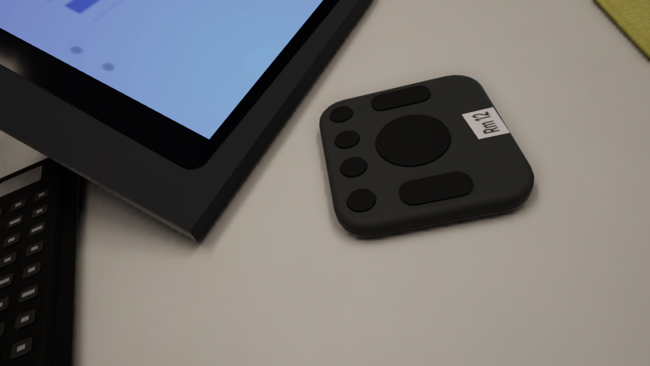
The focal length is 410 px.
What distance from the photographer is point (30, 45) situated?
0.697 ft

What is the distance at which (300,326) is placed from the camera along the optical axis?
0.511 feet

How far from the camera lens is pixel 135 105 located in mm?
207

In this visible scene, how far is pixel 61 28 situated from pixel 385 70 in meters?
0.182

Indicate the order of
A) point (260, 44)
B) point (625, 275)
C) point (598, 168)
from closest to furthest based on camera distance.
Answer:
point (625, 275), point (598, 168), point (260, 44)

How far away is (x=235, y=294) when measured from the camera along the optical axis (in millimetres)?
172

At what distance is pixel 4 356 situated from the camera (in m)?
0.157

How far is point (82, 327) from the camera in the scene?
17.8 centimetres

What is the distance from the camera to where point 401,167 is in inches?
7.18

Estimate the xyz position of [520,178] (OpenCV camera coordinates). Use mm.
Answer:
(78, -2, 164)

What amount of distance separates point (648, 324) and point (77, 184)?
273 mm

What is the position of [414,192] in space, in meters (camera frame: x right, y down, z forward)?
(0.037, 0.004, 0.170)

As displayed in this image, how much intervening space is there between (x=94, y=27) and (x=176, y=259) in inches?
5.46

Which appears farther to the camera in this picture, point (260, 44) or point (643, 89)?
point (260, 44)

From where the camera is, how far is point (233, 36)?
0.244m

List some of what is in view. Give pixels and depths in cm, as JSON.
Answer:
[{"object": "dark grey remote", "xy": [416, 131], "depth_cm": 19.4}]

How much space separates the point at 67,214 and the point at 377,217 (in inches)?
6.36

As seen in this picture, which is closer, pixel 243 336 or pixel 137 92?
pixel 243 336
